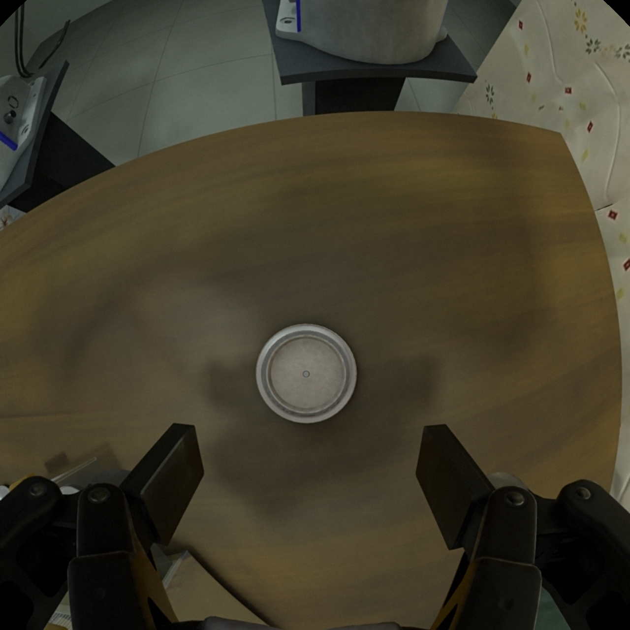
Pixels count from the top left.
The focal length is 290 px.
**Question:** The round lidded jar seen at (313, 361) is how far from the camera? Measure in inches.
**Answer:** around 6.8 inches

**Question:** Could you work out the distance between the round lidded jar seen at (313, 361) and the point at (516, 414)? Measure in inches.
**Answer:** around 6.8 inches

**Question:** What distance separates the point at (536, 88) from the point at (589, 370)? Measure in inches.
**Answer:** around 15.3 inches

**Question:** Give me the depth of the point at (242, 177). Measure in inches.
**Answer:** around 7.7 inches

